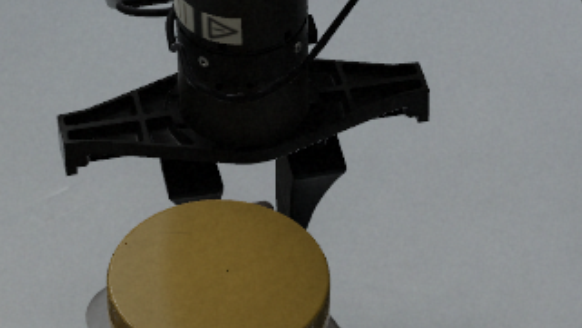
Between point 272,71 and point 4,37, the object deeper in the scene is point 4,37.
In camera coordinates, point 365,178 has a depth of 1.6 m.
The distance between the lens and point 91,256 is 1.6 m.
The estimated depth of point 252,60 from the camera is 1.4 m.
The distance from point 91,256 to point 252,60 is 0.2 m.
